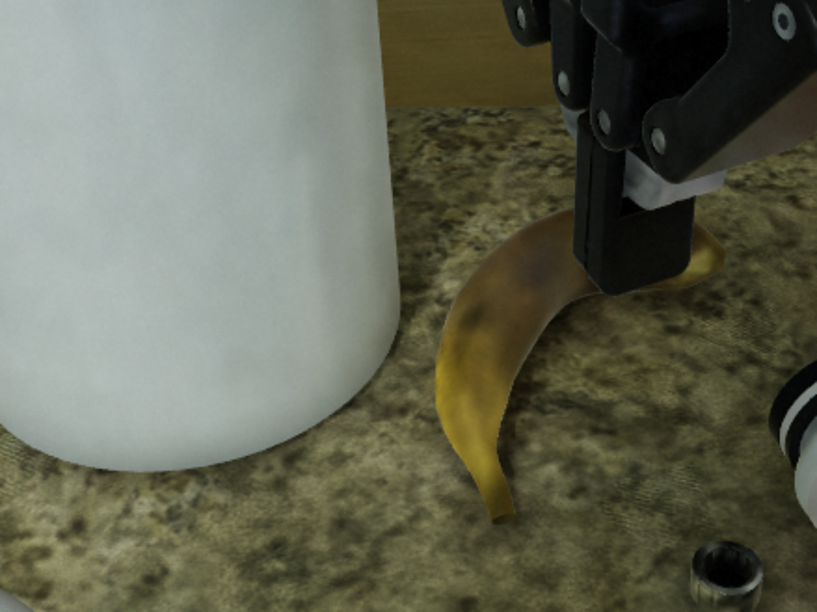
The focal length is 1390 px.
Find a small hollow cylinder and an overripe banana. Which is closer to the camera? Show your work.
Small hollow cylinder: at (730, 572), depth ≈ 40.3 cm
Overripe banana: at (538, 252), depth ≈ 48.5 cm
Compare the depths: 40.3 < 48.5
Closer: small hollow cylinder
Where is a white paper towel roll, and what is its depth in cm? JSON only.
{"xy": [10, 0], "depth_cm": 34.5}
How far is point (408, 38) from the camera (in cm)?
84.1
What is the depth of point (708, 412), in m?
0.461
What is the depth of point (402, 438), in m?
0.458
